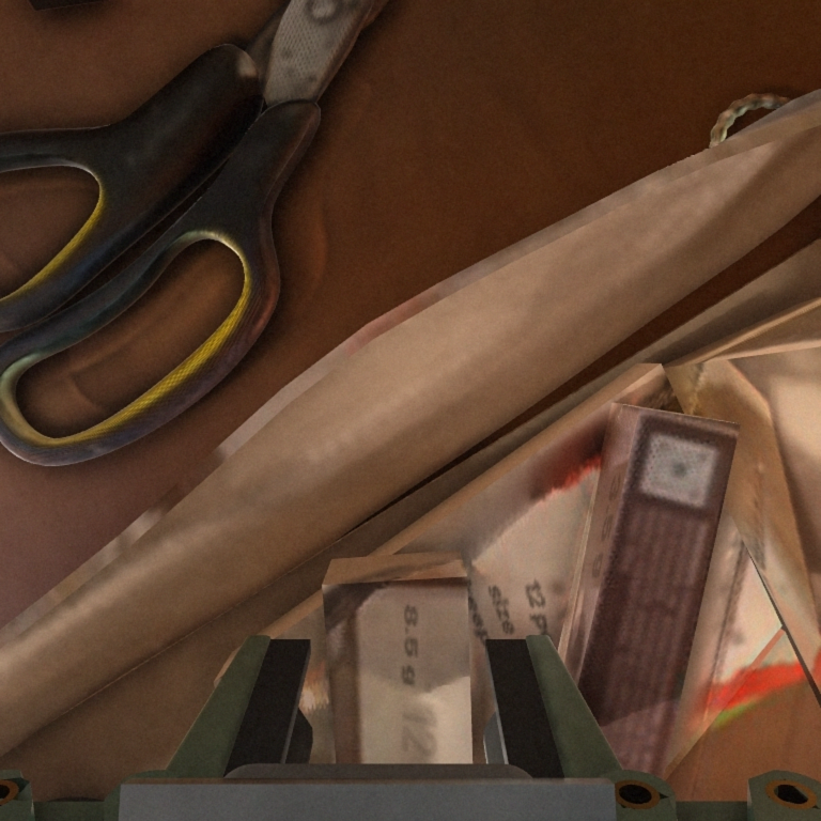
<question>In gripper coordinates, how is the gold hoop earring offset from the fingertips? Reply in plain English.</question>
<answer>It's 0.076 meters to the right, 0.113 meters up and 0.060 meters forward.</answer>
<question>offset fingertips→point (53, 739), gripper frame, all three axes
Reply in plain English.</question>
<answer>Approximately 0.083 meters to the left, 0.034 meters down and 0.040 meters forward.</answer>
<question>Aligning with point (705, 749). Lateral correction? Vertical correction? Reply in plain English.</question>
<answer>Shift it 0.067 meters to the right and 0.026 meters down.</answer>
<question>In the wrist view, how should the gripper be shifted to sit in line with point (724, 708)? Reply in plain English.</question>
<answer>Slide 0.071 meters to the right and 0.017 meters down.</answer>
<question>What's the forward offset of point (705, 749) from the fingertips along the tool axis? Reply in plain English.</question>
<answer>Estimated 0.023 meters.</answer>
